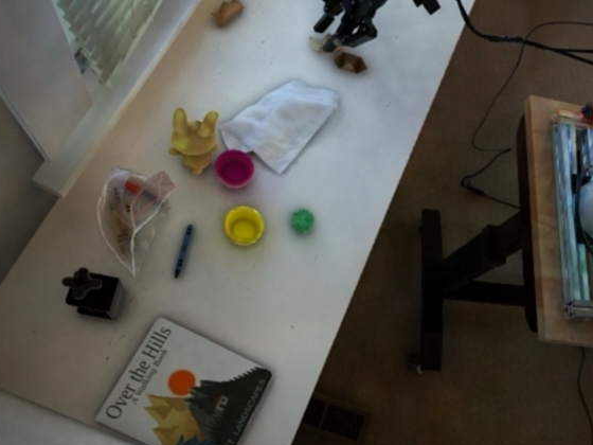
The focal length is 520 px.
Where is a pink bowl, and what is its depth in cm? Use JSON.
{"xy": [230, 163], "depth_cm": 83.1}
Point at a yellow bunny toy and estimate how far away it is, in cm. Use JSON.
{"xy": [197, 137], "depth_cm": 73.8}
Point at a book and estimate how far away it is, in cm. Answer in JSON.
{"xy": [173, 395], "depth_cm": 71.3}
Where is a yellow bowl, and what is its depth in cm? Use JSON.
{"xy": [240, 233], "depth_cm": 80.6}
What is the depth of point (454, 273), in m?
1.65
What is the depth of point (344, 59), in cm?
92.2
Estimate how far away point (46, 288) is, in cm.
72.5
